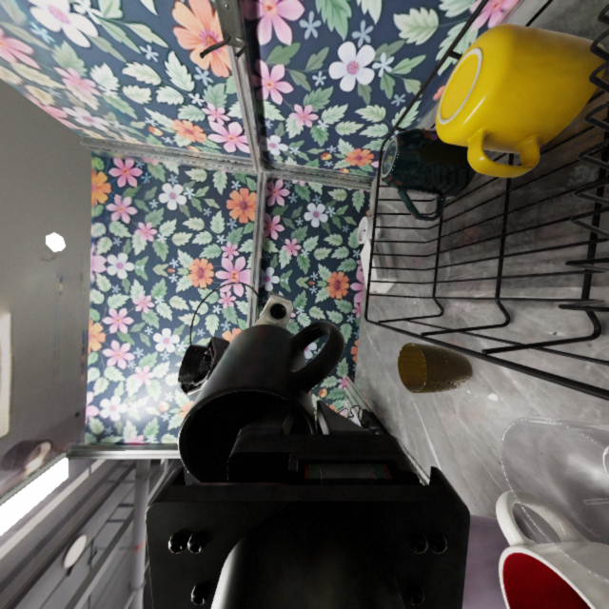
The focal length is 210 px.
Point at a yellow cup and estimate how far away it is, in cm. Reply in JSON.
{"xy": [503, 96], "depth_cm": 18.2}
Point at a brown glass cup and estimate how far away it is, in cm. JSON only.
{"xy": [452, 367], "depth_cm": 29.5}
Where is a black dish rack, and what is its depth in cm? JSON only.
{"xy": [578, 385], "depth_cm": 11.7}
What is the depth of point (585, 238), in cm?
20.3
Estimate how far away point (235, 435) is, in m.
0.17
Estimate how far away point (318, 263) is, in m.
0.81
